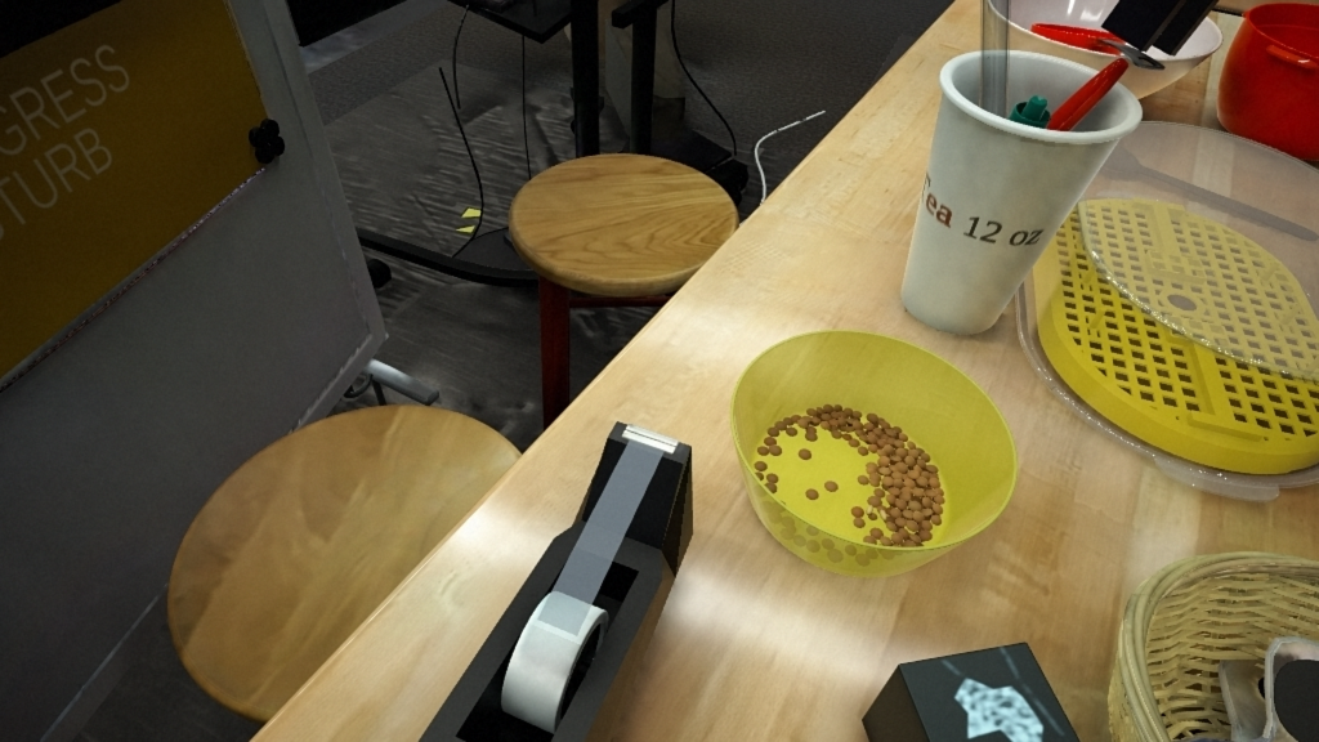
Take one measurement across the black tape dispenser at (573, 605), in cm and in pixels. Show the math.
Physical size ≈ 4.9 cm
Opposite edges: (528, 577), (646, 650)
Size in pixels = √((646 - 528)² + (650 - 577)²) = 139 px
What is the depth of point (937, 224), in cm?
38.5
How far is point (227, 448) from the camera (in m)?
1.083
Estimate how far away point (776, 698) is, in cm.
27.8
